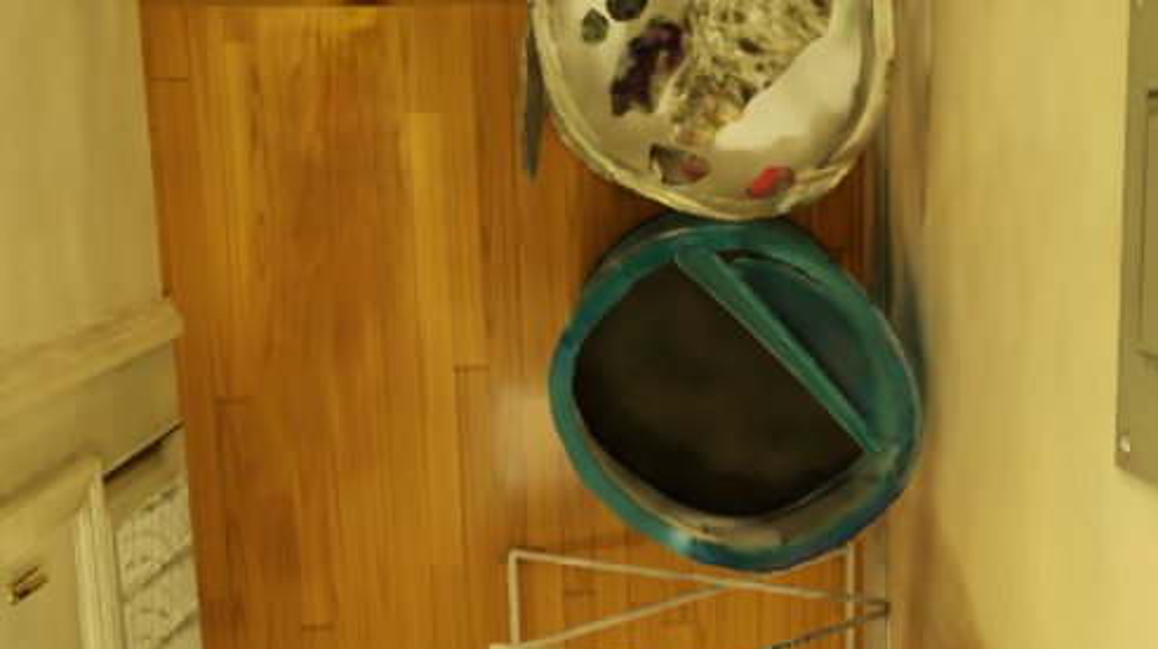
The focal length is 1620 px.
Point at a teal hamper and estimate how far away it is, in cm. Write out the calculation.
Pixel: (853, 391)
Edges: (614, 512), (849, 277)
Span in the image = √((849 − 614)² + (512 − 277)²) = 332 px
Physical span ≈ 40.8 cm
Depth = focal length × physical span ÷ span in the image = 1620 × 40.8 ÷ 332 = 199.1 cm
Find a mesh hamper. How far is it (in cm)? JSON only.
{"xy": [850, 142], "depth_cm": 197.7}
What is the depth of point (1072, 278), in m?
1.419
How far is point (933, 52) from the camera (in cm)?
197.7
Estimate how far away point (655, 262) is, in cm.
195.4
